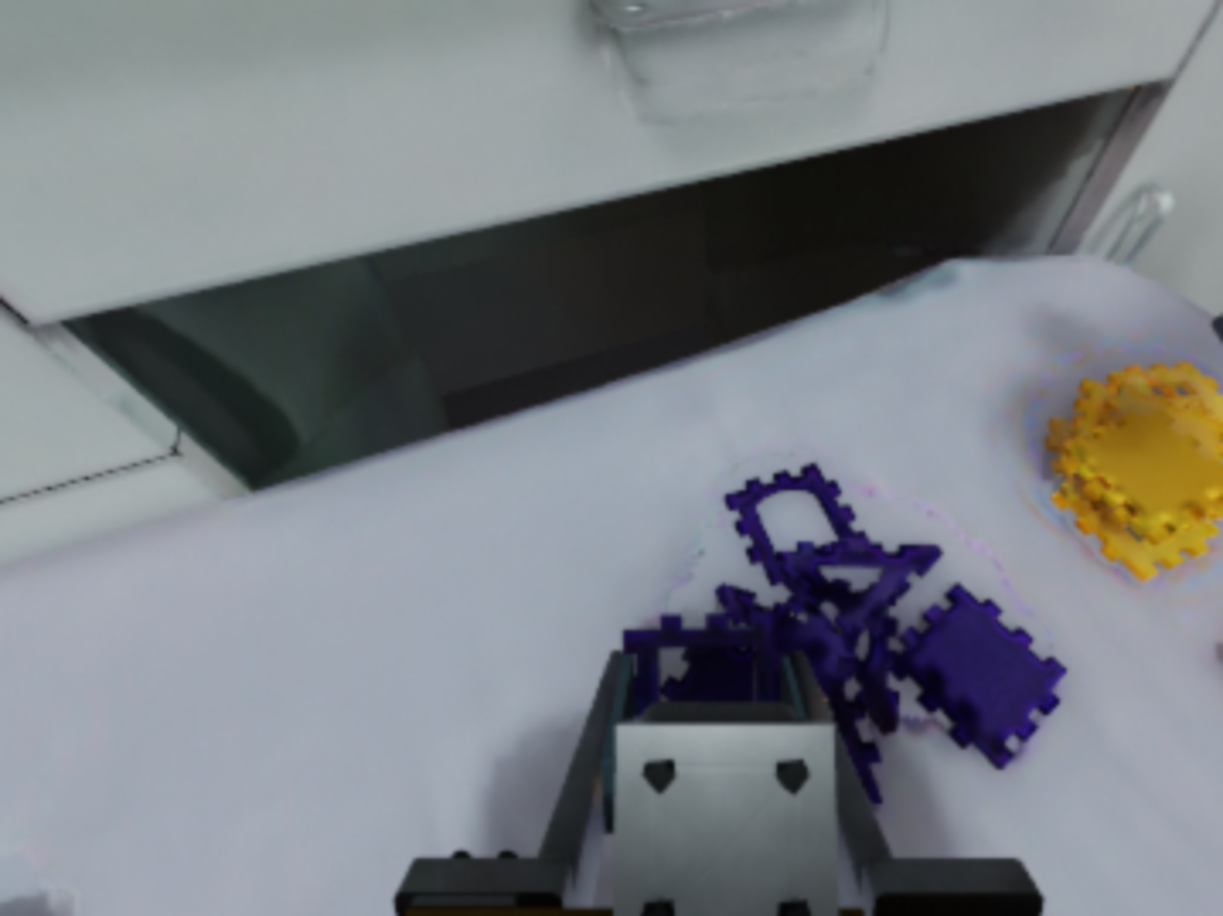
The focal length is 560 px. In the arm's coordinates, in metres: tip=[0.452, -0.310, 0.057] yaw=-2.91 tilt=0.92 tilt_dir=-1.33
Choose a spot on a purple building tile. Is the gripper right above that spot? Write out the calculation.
Purple building tile: at (849, 618)
Spot straight below the gripper: (706, 707)
Error right in the image ≈ 0.055 m
Error up in the image ≈ 0.032 m
Image right, in the arm's axes = (cos(yaw), sin(yaw)) = (cos(-2.91), sin(-2.91)) = (-0.973, -0.230)
Image up, in the arm's axes = (-sin(yaw), cos(yaw)) = (0.230, -0.973)
Move = error right × image right + error up × image up = 0.055 × (-0.973, -0.230) + 0.032 × (0.230, -0.973) = (-0.046, -0.044) m
New position = tip + move = (0.452, -0.310) + (-0.046, -0.044) = (0.406, -0.354) m
Length of the move = √((-0.046)² + (-0.044)²) = 0.064 m
Lined up (within 0.02 m)? 0.064 ≥ 0.02, so no
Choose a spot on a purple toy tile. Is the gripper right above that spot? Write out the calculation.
Purple toy tile: at (887, 723)
Spot straight below the gripper: (706, 707)
Error right in the image ≈ 0.063 m
Error up in the image ≈ -0.004 m
Image right, in the arm's axes = (cos(yaw), sin(yaw)) = (cos(-2.91), sin(-2.91)) = (-0.973, -0.230)
Image up, in the arm's axes = (-sin(yaw), cos(yaw)) = (0.230, -0.973)
Move = error right × image right + error up × image up = 0.063 × (-0.973, -0.230) + (-0.004) × (0.230, -0.973) = (-0.062, -0.011) m
New position = tip + move = (0.452, -0.310) + (-0.062, -0.011) = (0.390, -0.321) m
Length of the move = √((-0.062)² + (-0.011)²) = 0.063 m
Lined up (within 0.02 m)? 0.063 ≥ 0.02, so no
